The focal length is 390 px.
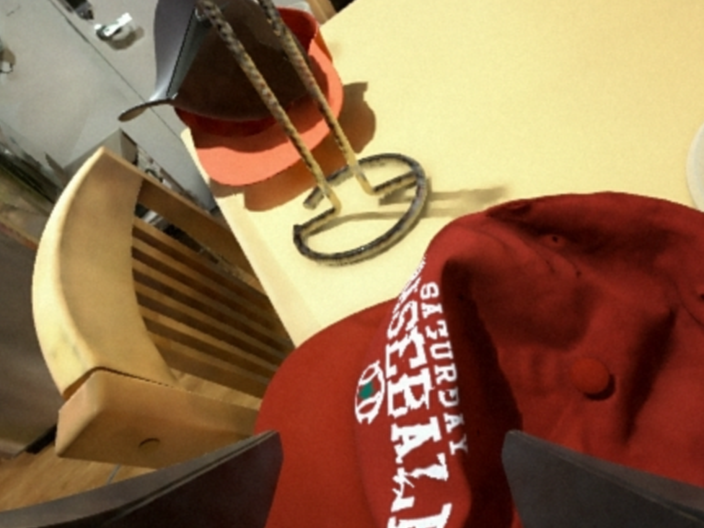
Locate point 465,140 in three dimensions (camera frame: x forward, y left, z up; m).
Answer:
(0.348, -0.104, 0.111)

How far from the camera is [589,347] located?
0.162m

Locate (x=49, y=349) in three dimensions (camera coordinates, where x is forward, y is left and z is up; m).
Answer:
(0.238, 0.171, -0.049)

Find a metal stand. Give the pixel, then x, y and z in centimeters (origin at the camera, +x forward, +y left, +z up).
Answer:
(315, 92), at (28.2, 2.3, 12.0)

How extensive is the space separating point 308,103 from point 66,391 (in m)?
0.340

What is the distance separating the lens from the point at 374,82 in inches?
20.39

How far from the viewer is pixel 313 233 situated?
371 mm

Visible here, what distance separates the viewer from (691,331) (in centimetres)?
15.3

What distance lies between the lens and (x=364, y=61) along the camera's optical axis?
1.900 feet

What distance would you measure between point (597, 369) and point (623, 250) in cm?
5.6

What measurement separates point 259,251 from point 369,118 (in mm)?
204

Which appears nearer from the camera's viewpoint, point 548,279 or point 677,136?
point 548,279

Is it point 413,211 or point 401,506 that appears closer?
point 401,506

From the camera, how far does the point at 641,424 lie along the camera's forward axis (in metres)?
0.156

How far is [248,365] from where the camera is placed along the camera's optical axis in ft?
1.380

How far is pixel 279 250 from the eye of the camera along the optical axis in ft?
1.252

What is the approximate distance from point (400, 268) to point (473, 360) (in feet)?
0.443

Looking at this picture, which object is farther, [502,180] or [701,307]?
[502,180]
